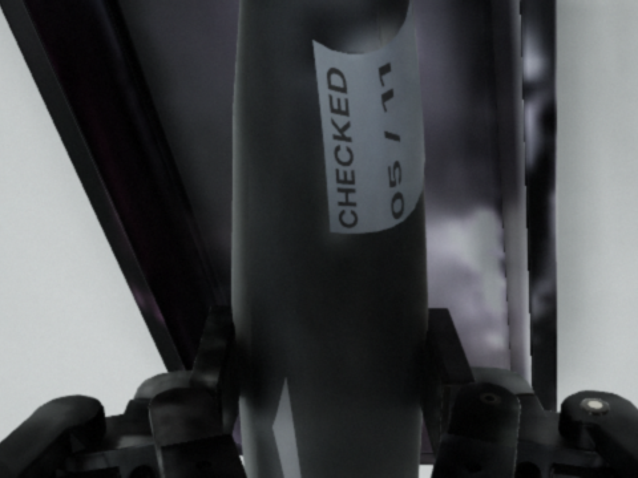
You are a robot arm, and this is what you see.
which of point (x=124, y=37) and point (x=359, y=380) does the camera see from farther away
Point (x=124, y=37) is deeper.
Is point (x=459, y=189) in excess of 100 mm from the lens? (Y/N)
Y
What is the depth value of point (x=489, y=136)? (Unit: mm)
195 mm or so.
